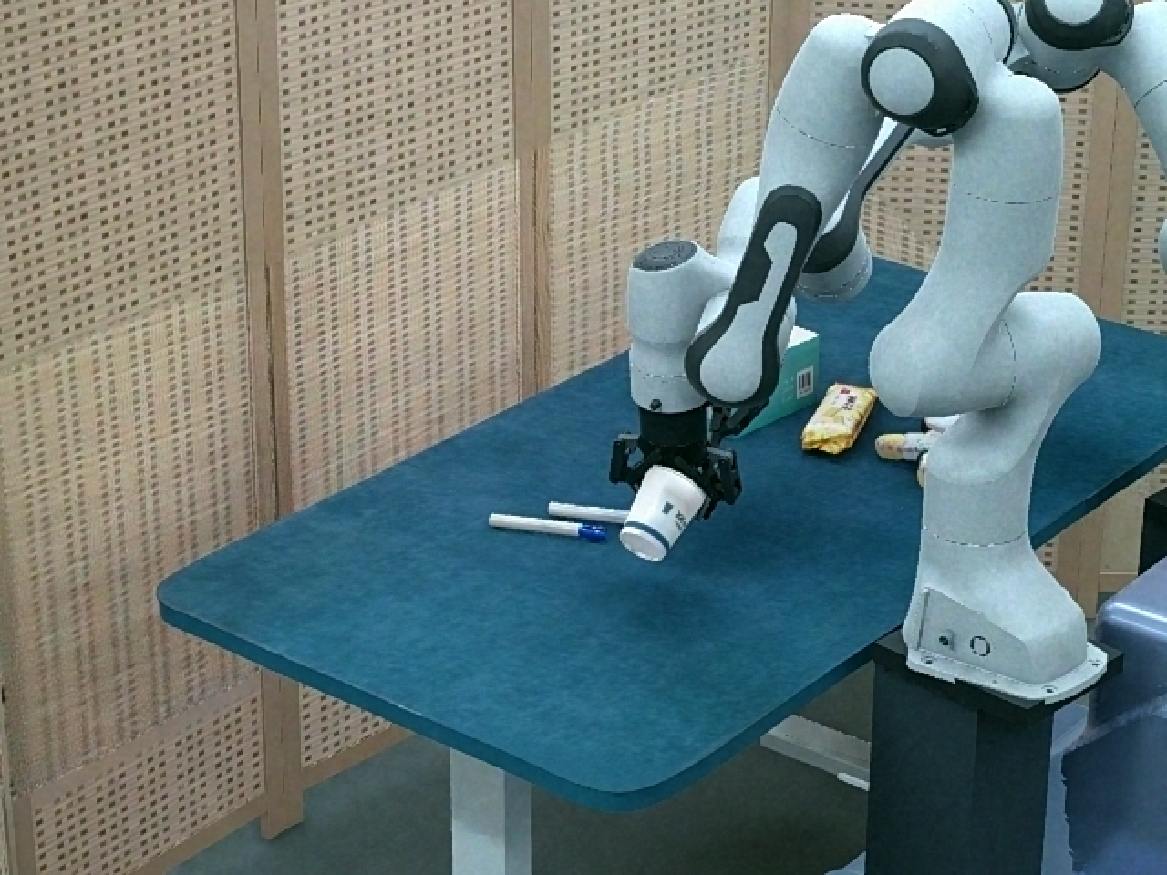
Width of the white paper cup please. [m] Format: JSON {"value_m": 0.06}
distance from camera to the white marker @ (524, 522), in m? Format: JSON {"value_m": 3.40}
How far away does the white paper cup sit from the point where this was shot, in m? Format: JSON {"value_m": 3.19}
